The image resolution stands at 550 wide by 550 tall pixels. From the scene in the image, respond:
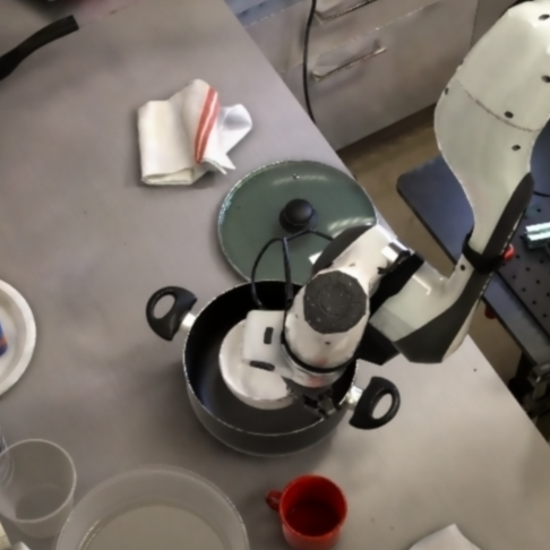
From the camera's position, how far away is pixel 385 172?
337.3 cm

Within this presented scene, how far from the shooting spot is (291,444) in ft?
6.425

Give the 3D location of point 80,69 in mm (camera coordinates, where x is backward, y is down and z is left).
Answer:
(-2378, -344, 325)

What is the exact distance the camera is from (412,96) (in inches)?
127.24

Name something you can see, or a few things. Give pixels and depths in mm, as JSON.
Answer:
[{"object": "red mug", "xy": [315, 516], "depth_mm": 1975}]

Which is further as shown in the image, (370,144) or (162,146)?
(370,144)

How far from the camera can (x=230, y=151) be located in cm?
229.1

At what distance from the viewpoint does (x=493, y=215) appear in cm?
151.8

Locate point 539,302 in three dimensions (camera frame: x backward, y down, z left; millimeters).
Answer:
(-2083, 40, -385)

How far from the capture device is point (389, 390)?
1.952 m

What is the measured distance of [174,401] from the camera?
6.783 ft

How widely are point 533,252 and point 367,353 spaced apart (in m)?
0.515

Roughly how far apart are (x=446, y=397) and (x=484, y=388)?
0.191 feet

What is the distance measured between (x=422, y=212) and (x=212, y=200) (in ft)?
1.085

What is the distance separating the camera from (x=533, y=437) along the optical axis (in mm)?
2035

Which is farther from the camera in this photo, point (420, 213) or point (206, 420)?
point (420, 213)

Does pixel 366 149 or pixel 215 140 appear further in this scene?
pixel 366 149

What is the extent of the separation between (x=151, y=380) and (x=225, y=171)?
38.4cm
